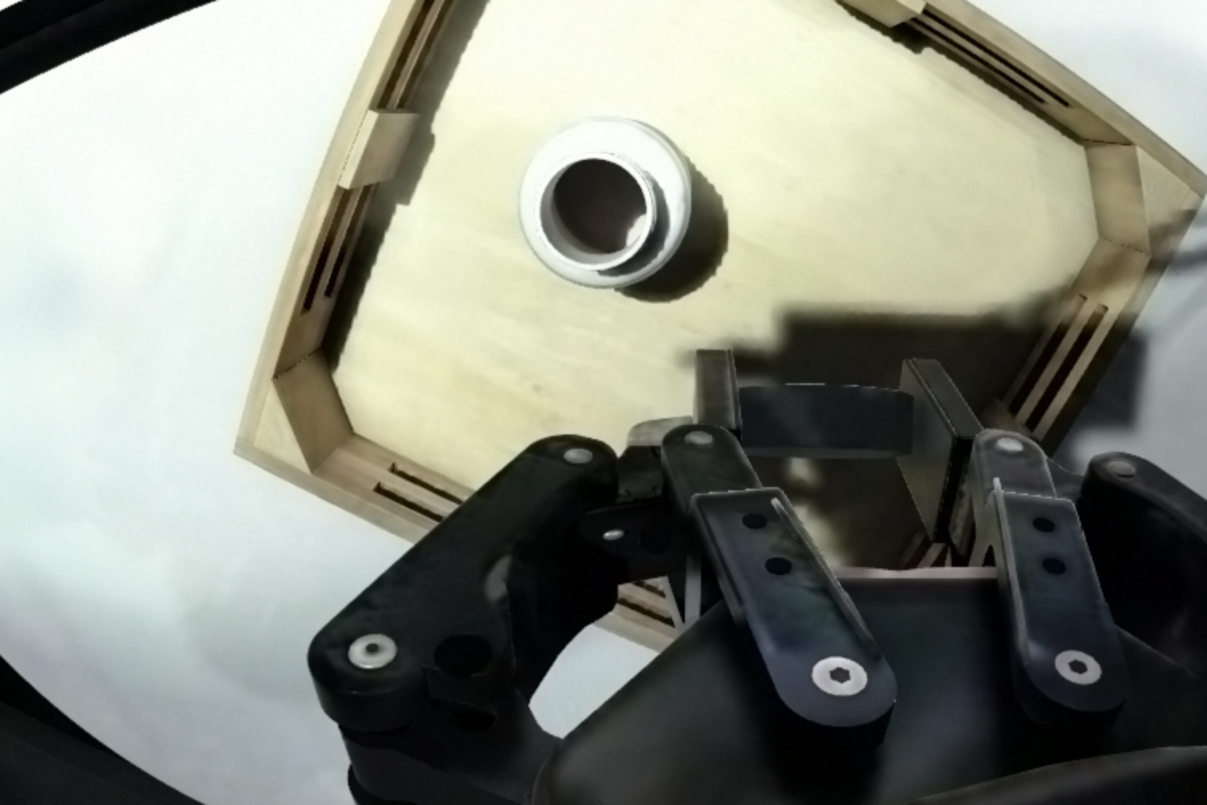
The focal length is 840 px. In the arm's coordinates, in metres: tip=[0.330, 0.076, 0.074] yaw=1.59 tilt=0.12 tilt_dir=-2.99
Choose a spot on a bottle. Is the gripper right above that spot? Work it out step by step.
Bottle: pixel (633, 184)
Spot straight below the gripper: (756, 261)
Offset right in the picture ≈ -0.050 m
Offset up in the picture ≈ 0.030 m
Picture right, in the arm's axes = (cos(yaw), sin(yaw)) = (cos(1.59), sin(1.59)) = (-0.019, 1.000)
Picture up, in the arm's axes = (-sin(yaw), cos(yaw)) = (-1.000, -0.019)
Move = offset right × picture right + offset up × picture up = -0.050 × (-0.019, 1.000) + 0.030 × (-1.000, -0.019) = (-0.029, -0.051) m
Target = tip + move = (0.330, 0.076) + (-0.029, -0.051) = (0.301, 0.025) m
Length of the move = √((-0.029)² + (-0.051)²) = 0.059 m
Lined up (within 0.02 m)? 0.059 ≥ 0.02, so no
